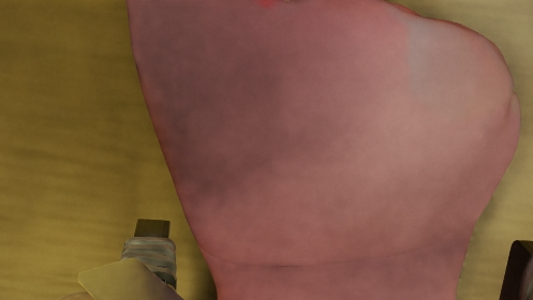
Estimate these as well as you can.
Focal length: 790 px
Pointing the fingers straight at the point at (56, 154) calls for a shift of 6.0 cm to the left and 2.0 cm up.
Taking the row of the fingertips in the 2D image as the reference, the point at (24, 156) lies above it.
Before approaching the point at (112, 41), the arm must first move 4.7 cm to the left and 4.5 cm up.
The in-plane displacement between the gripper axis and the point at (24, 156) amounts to 6.7 cm to the left and 2.0 cm up.
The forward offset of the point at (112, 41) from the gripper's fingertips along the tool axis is 1.1 cm.
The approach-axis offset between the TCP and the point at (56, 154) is 1.1 cm.
